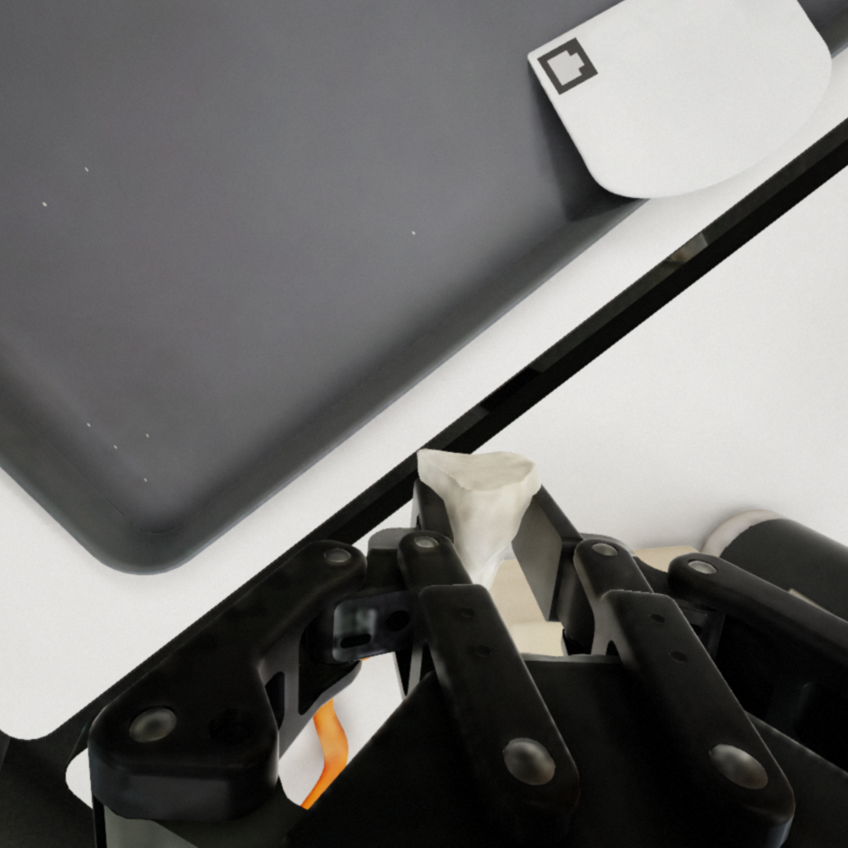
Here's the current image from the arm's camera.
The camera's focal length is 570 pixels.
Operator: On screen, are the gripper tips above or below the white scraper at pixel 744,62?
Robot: In the photo, the gripper tips are below the white scraper at pixel 744,62.
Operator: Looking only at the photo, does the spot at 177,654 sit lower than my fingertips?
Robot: Yes.
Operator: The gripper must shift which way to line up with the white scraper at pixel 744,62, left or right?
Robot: The answer is right.
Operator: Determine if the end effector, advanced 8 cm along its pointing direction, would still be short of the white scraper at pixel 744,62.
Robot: yes
